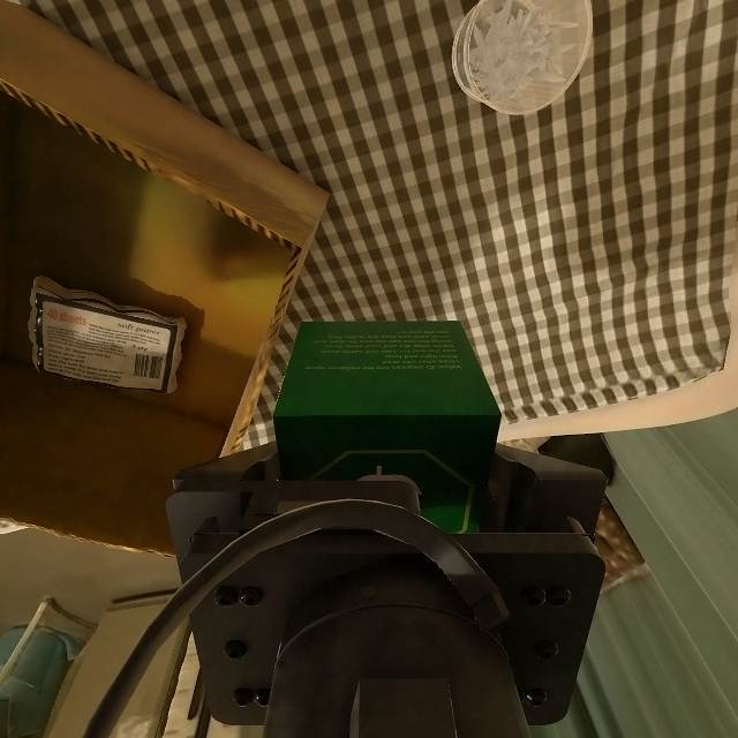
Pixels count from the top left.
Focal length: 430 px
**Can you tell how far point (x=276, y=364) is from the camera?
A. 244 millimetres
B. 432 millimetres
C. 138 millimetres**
B. 432 millimetres

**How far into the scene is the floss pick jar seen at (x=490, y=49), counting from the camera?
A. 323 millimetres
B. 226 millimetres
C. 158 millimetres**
B. 226 millimetres

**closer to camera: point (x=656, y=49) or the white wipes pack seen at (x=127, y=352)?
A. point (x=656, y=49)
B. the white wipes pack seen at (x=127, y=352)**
A. point (x=656, y=49)

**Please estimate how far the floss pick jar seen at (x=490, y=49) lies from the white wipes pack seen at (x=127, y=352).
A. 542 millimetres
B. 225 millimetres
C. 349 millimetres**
C. 349 millimetres

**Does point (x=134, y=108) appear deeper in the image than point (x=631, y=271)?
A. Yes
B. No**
B. No

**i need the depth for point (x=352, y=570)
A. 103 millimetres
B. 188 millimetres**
A. 103 millimetres

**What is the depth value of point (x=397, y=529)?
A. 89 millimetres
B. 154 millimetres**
A. 89 millimetres

